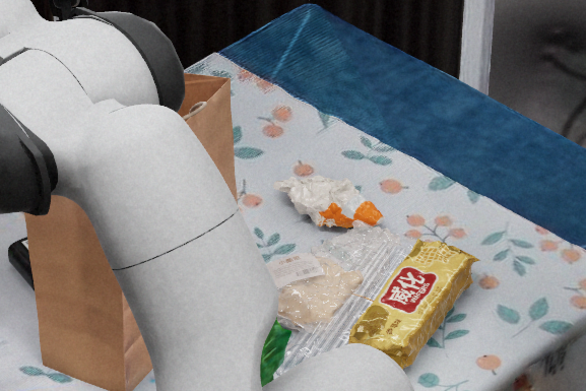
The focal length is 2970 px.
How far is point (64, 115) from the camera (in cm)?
230.3
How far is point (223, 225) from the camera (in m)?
2.272
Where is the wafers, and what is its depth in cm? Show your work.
Pixel: (411, 283)
Endpoints: (386, 280), (442, 322)
Span in the image = √((442 - 386)² + (322 - 280)²) = 70 px
True span ≈ 7.0 cm
Depth = focal length · true span / span in the image = 2970 · 7.0 / 70 = 297.0 cm
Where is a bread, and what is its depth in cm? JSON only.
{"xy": [323, 272], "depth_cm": 299.0}
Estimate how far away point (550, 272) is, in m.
3.055
